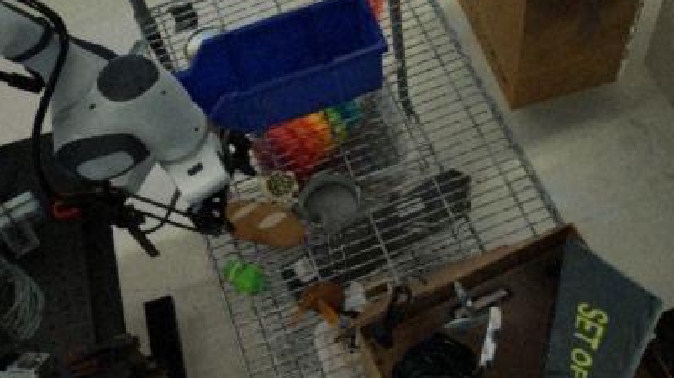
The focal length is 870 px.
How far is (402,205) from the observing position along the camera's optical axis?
1.92 m

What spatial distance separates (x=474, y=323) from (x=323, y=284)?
31.0cm

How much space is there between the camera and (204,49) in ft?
4.70

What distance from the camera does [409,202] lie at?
75.45 inches

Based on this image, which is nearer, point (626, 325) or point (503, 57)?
point (626, 325)

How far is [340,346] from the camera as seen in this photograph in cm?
169.5

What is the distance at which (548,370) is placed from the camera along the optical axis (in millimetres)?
992

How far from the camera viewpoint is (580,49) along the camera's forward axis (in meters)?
2.12

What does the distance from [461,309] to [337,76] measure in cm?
48.0

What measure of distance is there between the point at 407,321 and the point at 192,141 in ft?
1.16

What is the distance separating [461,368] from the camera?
1011mm

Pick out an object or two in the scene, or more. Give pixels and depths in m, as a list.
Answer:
- silver pot (340,195): 1.404 m
- dark green-grey box (587,331): 0.993 m

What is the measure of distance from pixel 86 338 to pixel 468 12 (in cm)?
152.5

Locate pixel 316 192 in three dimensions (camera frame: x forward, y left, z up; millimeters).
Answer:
(1413, 33, -5)

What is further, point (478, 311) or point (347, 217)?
point (347, 217)

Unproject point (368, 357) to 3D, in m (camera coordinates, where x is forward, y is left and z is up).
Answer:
(1.055, -0.038, -0.203)

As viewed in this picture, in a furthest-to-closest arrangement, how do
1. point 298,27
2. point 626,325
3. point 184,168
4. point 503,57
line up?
point 503,57 → point 298,27 → point 184,168 → point 626,325

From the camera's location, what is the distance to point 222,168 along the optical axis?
1.09 meters
